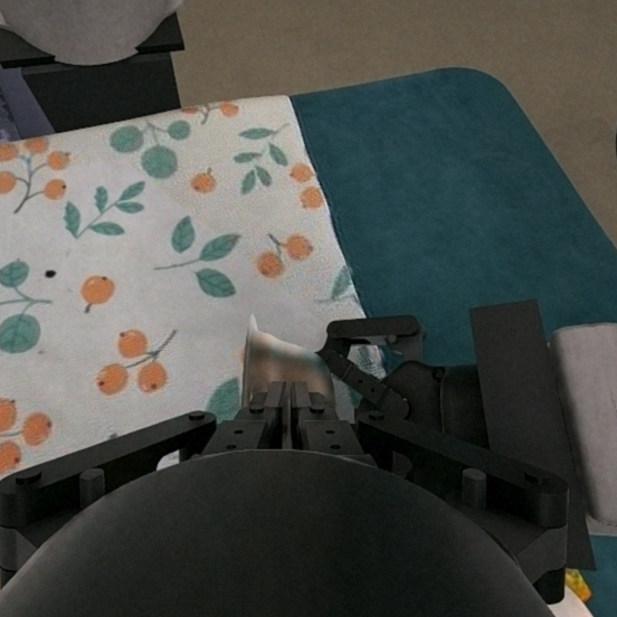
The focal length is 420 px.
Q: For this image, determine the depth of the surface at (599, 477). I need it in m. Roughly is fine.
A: approx. 0.14 m
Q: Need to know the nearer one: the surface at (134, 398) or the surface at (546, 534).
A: the surface at (546, 534)
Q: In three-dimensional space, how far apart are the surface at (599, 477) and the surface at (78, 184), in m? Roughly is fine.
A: approx. 0.39 m
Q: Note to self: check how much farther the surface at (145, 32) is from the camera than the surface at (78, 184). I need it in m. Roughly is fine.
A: approx. 0.05 m
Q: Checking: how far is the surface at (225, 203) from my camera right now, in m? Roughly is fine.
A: approx. 0.36 m
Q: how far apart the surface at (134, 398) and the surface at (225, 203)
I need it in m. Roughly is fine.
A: approx. 0.17 m
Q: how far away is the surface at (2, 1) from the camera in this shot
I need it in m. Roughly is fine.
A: approx. 0.36 m
